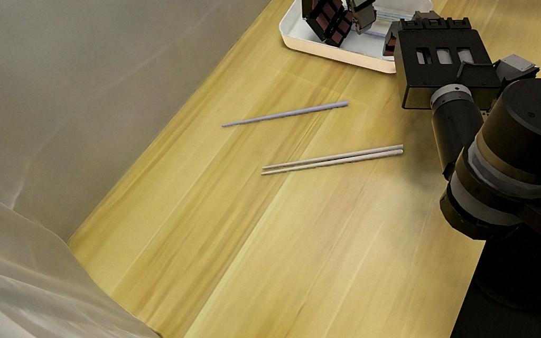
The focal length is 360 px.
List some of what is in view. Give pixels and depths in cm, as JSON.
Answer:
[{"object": "periwinkle chopstick", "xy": [286, 114], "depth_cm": 69.0}, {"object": "light grey chopstick", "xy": [276, 171], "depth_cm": 63.4}]

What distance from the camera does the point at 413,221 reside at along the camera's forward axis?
56.1 centimetres

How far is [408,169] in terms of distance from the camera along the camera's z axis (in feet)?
1.98

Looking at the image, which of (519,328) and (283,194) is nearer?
(283,194)

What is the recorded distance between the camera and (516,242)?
644mm

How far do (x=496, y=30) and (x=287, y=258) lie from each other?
62.4cm

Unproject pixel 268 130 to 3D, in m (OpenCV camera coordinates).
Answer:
(-0.005, -0.075, 0.686)

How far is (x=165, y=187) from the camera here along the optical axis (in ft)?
2.16

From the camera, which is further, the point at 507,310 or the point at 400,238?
the point at 507,310

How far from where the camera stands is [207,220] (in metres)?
0.61

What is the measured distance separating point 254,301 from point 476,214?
34.8 cm

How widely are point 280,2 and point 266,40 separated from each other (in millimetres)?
129

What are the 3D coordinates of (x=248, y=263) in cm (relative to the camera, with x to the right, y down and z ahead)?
(-3.6, 15.0, 56.8)

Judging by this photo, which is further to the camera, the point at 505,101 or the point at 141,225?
the point at 141,225

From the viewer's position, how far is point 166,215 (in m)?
0.63

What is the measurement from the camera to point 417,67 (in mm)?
453

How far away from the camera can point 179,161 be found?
0.68 meters

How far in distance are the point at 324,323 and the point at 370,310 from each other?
0.221 feet
